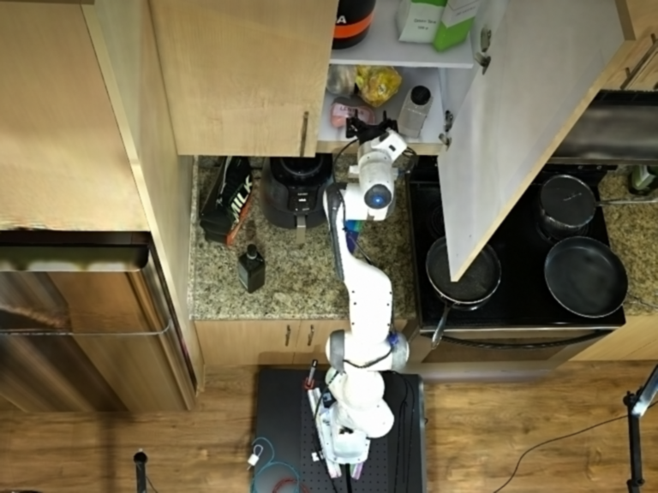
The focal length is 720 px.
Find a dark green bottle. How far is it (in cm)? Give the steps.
Pixel: (248, 268)
Edge pixels: (239, 272), (265, 272)
Size in the image = 265 - 239 = 26 px
Physical size ≈ 9.1 cm
Distance = focal length · physical size / size in the image = 720 · 9.1 / 26 = 252.0 cm
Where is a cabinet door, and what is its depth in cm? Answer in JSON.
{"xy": [538, 95], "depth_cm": 143.2}
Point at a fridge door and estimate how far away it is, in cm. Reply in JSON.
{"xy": [80, 383], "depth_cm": 271.1}
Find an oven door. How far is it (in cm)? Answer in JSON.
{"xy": [493, 352], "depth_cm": 291.7}
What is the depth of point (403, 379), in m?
2.635
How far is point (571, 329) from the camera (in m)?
2.658
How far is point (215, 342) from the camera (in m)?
2.967
